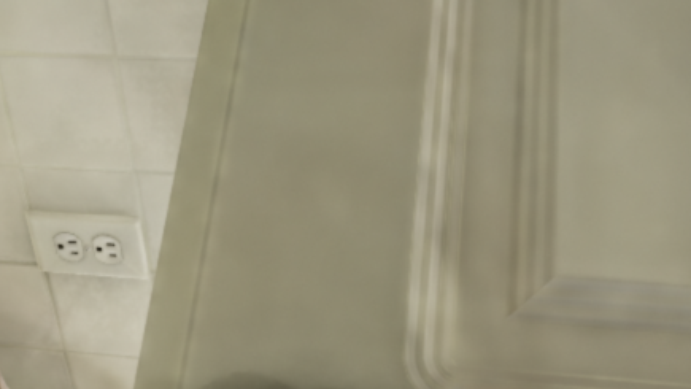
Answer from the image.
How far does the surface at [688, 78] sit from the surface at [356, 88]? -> Looks like 0.074 meters.
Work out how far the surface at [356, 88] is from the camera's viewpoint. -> Somewhere near 0.220 meters.
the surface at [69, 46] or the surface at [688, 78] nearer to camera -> The surface at [688, 78] is closest.
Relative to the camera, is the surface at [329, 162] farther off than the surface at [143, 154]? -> No
